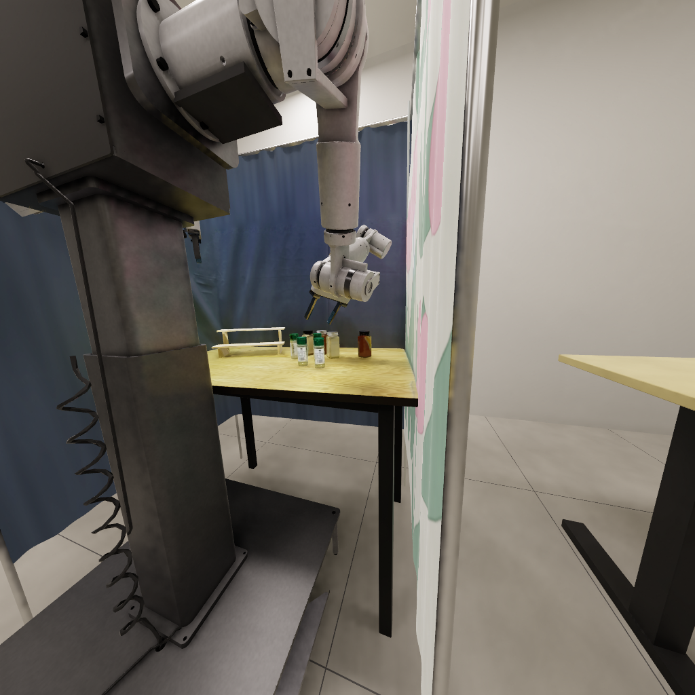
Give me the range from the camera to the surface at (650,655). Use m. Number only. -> 0.565
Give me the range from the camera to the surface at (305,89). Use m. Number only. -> 0.245
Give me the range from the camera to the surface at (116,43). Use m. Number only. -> 0.256
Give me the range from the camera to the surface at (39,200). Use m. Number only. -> 0.334
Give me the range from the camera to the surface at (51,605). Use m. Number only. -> 0.491
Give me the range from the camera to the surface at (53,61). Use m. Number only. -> 0.256
